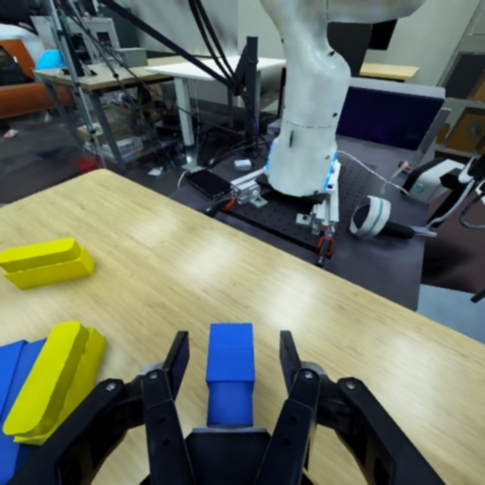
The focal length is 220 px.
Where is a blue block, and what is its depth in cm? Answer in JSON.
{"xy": [238, 412], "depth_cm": 12.9}
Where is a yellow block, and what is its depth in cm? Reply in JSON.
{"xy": [72, 262], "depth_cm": 32.4}
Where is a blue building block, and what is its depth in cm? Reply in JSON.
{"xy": [242, 341], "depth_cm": 15.6}
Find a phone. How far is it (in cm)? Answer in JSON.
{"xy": [200, 177], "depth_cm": 65.2}
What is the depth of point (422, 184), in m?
0.563
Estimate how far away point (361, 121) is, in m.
0.865
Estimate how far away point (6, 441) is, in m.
0.189
